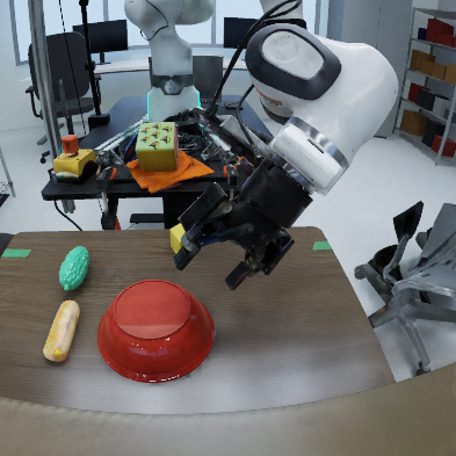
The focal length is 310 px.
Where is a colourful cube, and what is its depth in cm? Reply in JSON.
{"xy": [160, 147], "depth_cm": 59.4}
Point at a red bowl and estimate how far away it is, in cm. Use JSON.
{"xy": [172, 325], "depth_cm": 34.9}
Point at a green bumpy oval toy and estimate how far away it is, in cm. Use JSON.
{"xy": [70, 280], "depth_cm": 43.3}
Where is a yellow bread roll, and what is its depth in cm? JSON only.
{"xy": [71, 312], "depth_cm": 39.8}
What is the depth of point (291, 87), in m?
0.289
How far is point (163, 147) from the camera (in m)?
0.593
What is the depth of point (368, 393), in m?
0.191
